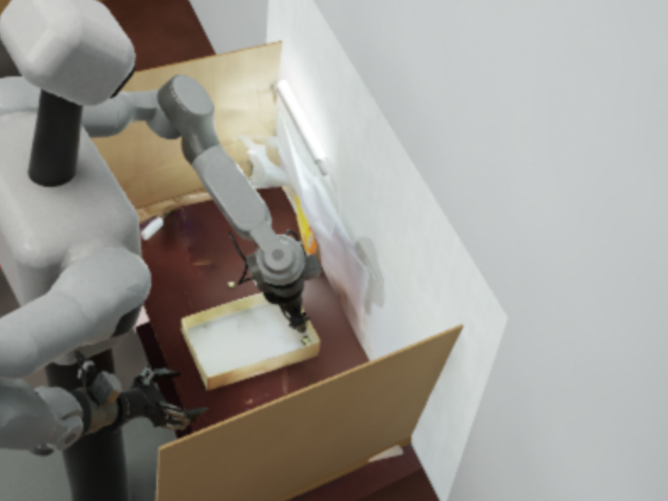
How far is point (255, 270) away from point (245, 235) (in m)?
0.071

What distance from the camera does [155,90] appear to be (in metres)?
2.116

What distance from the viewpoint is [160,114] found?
209.4cm

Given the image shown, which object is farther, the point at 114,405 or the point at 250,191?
the point at 250,191

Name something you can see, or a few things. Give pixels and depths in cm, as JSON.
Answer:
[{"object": "wall sheeting panel", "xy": [334, 277], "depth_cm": 240.1}, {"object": "tray", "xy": [238, 330], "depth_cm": 233.6}, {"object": "translucent sheet", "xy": [320, 199], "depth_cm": 234.1}]

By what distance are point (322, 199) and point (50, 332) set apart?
926 millimetres

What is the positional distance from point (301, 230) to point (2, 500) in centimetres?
93.7

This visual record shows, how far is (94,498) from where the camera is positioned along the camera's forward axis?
2.384 m

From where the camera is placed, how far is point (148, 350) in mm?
2296

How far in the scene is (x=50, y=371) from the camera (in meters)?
2.045

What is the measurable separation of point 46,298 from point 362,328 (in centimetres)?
89.0

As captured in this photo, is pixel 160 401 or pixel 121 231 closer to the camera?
pixel 121 231

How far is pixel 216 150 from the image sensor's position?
2.089m

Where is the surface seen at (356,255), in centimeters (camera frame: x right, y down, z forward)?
(4.4, 1.0, 223.1)

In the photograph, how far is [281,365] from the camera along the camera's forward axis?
2.282 metres

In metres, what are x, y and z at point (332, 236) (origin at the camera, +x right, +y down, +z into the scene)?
(-0.004, -0.029, 2.321)

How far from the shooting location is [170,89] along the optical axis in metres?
2.071

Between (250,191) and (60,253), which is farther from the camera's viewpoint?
(250,191)
